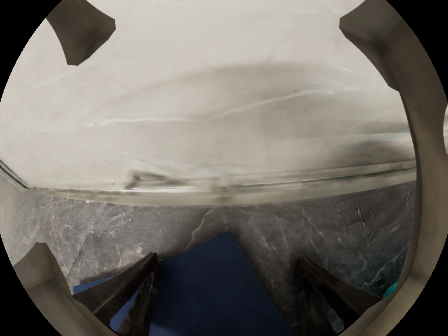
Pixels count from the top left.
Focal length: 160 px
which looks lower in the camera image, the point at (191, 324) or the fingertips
In the camera image, the point at (191, 324) appears lower than the fingertips.
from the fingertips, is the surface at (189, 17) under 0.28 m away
yes
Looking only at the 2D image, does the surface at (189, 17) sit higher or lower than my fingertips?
The surface at (189, 17) is higher in the 2D image.
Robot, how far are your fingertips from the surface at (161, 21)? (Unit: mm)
Something like 140 mm.
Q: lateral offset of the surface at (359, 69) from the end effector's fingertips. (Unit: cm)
About 7.8 cm to the right.
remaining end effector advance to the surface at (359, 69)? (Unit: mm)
15 mm.
